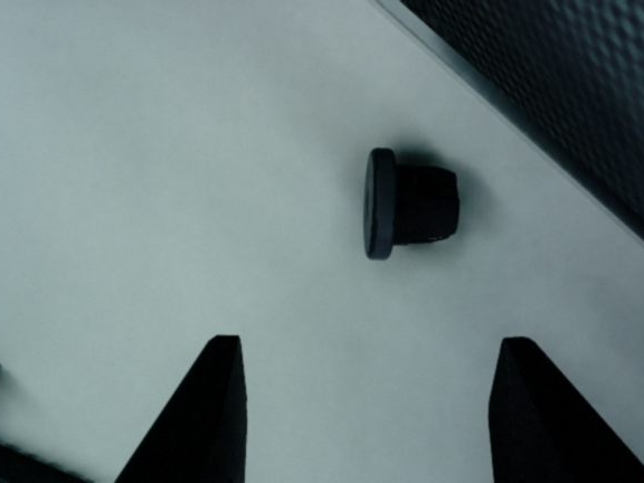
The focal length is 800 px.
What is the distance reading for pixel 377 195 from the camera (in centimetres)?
12.5

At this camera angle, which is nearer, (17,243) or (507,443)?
(507,443)

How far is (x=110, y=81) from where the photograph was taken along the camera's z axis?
0.154m

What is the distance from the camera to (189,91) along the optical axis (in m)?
0.150

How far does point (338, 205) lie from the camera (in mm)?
147

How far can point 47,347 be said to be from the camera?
0.173 meters

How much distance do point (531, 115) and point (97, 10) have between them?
0.095 m

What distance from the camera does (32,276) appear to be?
170mm

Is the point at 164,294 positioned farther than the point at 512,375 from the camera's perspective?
Yes

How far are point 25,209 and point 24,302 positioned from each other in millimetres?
21

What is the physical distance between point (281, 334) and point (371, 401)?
2.2cm

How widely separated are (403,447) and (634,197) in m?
0.066

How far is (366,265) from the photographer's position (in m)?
0.148

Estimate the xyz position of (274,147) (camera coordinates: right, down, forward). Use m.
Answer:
(-0.009, -0.017, 0.148)

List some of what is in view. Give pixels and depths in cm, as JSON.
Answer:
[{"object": "black rubber stopper", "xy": [427, 198], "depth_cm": 12.8}]

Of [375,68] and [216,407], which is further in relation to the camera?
[375,68]

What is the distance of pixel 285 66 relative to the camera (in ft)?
0.470

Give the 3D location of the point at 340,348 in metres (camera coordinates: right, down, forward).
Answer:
(0.004, 0.020, 0.153)
